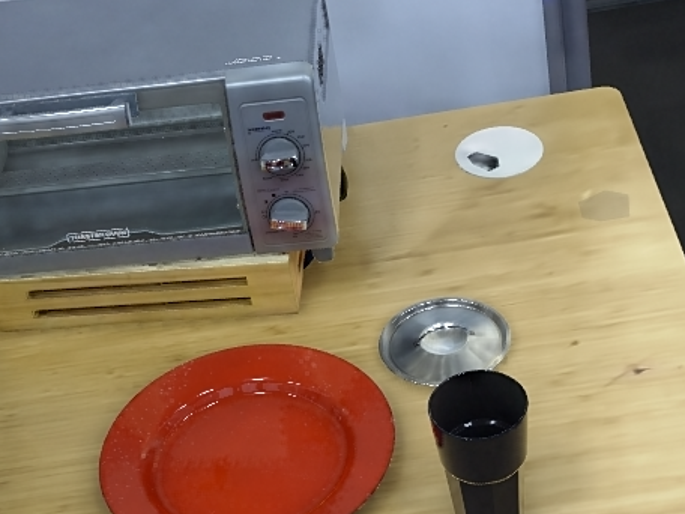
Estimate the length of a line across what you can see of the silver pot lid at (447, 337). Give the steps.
Real size ≈ 12.1 cm
Edge pixels: (381, 358), (506, 320)
Size in pixels = √((506 - 381)² + (358 - 320)²) = 131 px
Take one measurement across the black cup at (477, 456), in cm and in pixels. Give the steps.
Real size ≈ 6.8 cm
Edge pixels: (439, 456), (526, 456)
Size in pixels = 526 - 439 = 87 px
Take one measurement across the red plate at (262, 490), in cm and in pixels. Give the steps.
Real size ≈ 25.7 cm
Edge pixels: (100, 452), (393, 452)
Size in pixels = 393 - 100 = 293 px
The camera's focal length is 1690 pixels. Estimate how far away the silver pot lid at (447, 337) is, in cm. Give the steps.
Distance = focal length · real size / size in pixels = 1690 · 12.1 / 131 = 156.1 cm
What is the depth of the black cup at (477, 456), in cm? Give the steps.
Distance = focal length · real size / size in pixels = 1690 · 6.8 / 87 = 132.1 cm
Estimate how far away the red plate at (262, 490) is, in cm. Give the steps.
Distance = focal length · real size / size in pixels = 1690 · 25.7 / 293 = 148.2 cm
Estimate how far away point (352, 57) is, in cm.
204.6
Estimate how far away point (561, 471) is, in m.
1.41
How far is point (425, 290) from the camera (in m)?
1.62
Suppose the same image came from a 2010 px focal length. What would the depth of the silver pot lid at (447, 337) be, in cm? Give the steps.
Distance = focal length · real size / size in pixels = 2010 · 12.1 / 131 = 185.7 cm
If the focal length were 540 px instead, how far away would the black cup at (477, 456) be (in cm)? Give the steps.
Distance = focal length · real size / size in pixels = 540 · 6.8 / 87 = 42.2 cm
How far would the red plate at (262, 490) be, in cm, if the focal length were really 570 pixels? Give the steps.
Distance = focal length · real size / size in pixels = 570 · 25.7 / 293 = 50.0 cm
